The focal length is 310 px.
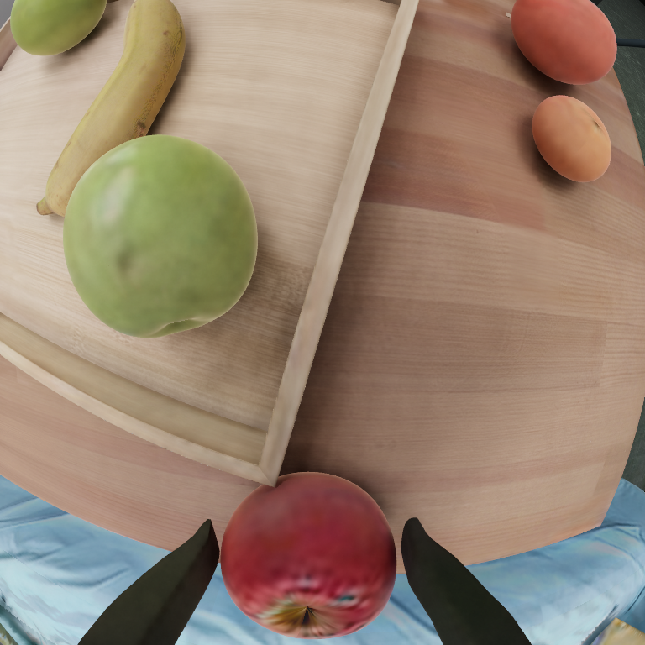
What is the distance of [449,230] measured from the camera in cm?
14.1

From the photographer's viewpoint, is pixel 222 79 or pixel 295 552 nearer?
pixel 295 552

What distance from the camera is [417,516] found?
5.91 inches

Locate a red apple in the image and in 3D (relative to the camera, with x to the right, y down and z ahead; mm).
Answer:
[333,585], at (4, 88, 79)

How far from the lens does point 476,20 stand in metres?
0.130

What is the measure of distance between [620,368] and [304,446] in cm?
21.5

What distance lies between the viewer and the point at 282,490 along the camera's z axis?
0.353 ft

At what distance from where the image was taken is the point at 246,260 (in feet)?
0.310

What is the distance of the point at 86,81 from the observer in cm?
12.9

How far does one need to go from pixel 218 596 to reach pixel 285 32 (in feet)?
1.794

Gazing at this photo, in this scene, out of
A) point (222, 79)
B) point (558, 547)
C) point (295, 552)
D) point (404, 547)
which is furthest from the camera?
point (558, 547)

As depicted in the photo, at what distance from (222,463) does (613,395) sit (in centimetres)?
24.2

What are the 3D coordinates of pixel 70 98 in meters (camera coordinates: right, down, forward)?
(-0.178, -0.158, 0.130)

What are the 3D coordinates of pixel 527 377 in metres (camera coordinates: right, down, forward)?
(0.112, 0.030, 0.145)

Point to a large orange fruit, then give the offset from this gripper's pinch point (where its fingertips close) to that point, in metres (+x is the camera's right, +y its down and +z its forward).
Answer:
(547,55), offset (0.139, -0.255, -0.011)

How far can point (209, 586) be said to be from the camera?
0.944 ft

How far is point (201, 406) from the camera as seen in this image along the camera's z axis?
143 mm

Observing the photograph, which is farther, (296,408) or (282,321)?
(282,321)

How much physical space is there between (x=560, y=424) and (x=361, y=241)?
0.163 meters
